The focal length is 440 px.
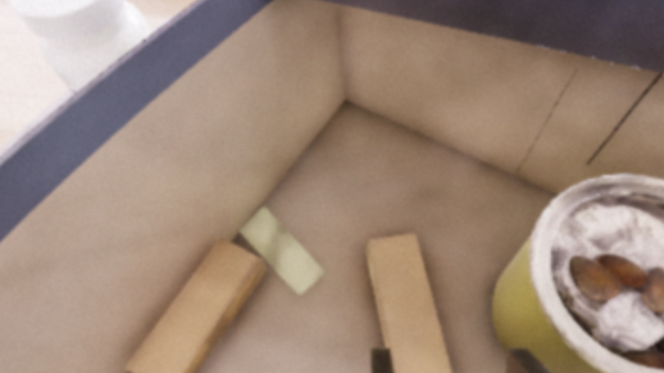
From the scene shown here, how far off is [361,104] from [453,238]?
0.11 m

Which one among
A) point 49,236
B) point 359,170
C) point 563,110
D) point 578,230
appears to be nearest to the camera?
point 49,236

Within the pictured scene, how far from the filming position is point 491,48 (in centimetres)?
20.5

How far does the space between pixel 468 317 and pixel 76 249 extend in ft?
0.57

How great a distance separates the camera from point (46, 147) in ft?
0.47

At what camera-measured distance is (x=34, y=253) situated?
5.92 inches

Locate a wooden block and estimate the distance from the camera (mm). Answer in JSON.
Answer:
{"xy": [219, 304], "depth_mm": 208}

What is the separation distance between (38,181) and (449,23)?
0.496 ft

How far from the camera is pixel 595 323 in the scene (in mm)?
172

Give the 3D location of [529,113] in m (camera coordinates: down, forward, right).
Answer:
(-0.034, 0.219, 0.096)

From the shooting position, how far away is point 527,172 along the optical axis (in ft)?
0.82

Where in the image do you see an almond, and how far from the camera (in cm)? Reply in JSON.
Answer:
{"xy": [593, 279], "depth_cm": 16.6}

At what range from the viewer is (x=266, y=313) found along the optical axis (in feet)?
0.72

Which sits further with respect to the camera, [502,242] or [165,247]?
[502,242]

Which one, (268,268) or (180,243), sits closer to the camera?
(180,243)

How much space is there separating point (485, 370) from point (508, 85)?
0.442 feet

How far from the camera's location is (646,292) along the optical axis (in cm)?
16.4

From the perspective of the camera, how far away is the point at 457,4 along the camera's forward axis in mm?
164

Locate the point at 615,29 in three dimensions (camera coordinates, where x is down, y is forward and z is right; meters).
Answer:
(-0.051, 0.151, 0.094)
